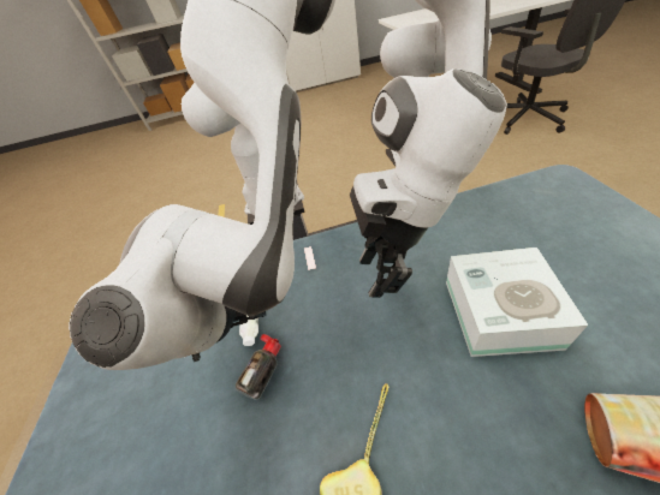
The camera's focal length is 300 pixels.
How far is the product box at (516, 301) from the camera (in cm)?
53.4
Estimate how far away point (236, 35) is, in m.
0.290
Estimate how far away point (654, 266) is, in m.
0.609
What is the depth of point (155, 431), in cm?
52.4
